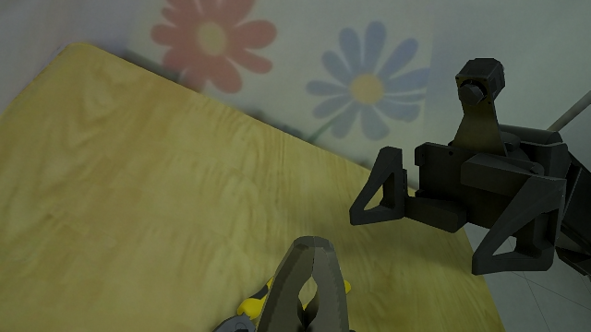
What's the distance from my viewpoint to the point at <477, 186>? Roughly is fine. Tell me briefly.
I'd estimate 33 centimetres.
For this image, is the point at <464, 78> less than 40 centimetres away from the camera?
yes
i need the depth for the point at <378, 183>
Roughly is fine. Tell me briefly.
Approximately 35 centimetres.
